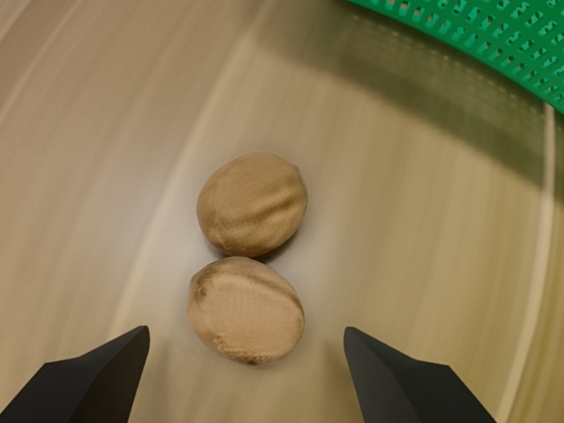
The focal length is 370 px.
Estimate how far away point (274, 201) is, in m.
0.104
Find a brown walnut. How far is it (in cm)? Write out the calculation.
Position in the image: (233, 303)
Endpoints: (189, 283), (300, 339)
Apparent size = sqrt((300 - 189)**2 + (339 - 283)**2) = 124 px
Real size ~ 3.6 cm
Depth = focal length * real size / apparent size = 370 * 3.6 / 124 = 10.7 cm
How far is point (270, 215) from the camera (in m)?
0.104
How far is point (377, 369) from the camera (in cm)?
6.8
